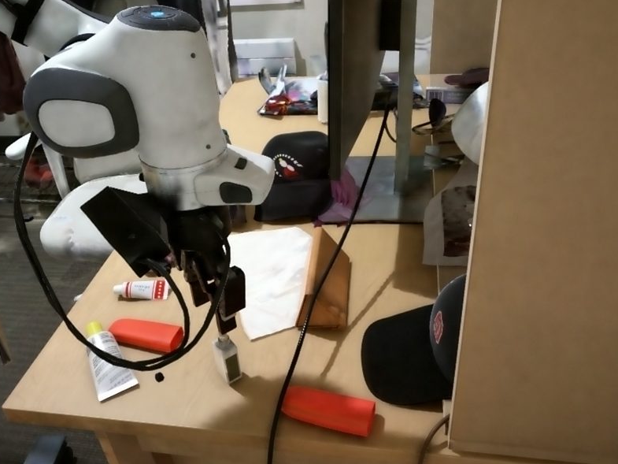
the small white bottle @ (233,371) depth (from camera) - 29.1 in.
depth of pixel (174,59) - 19.3 in.
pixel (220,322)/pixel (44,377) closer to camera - Pixel (220,322).
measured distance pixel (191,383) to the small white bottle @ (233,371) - 2.4 in.
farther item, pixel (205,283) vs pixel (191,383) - Pixel (191,383).
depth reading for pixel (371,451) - 26.0 in.
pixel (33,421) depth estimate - 29.1 in.
